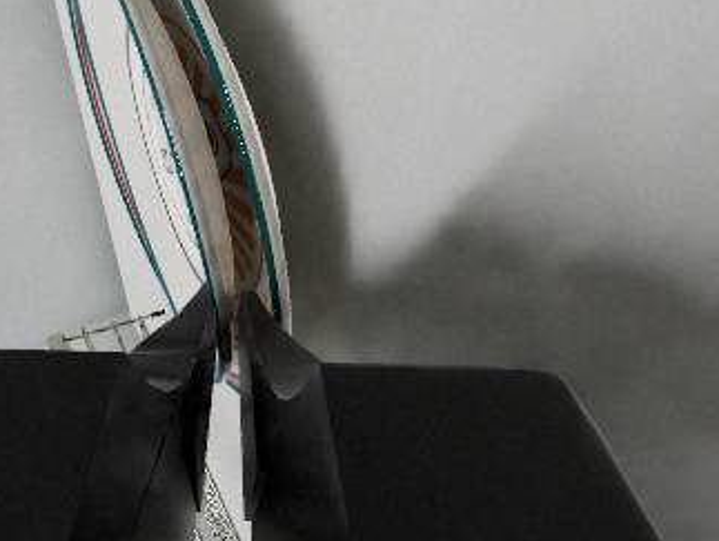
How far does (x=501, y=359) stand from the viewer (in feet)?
0.320

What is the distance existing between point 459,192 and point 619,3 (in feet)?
0.117

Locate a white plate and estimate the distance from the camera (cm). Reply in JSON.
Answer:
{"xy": [148, 150], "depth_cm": 20.6}

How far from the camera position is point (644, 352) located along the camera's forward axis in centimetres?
7.7

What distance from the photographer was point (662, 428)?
0.265 ft

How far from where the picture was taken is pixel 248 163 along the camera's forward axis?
8.8 cm

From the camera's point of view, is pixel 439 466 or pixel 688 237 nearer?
pixel 439 466

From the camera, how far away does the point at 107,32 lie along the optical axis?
162mm

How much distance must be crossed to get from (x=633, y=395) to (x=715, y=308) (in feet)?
0.064

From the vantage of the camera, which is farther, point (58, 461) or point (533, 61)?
point (533, 61)

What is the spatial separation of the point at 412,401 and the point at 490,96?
0.054 meters

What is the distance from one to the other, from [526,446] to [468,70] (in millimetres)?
57

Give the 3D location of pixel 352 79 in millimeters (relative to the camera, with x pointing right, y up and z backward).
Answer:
(-3, 42, -90)

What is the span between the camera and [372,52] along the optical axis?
83 mm

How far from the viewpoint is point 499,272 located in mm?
88

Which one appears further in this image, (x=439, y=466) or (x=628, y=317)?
(x=628, y=317)

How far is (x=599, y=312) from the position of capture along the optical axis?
0.078 m

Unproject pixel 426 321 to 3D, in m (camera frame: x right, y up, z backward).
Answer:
(0.011, -0.009, -0.110)
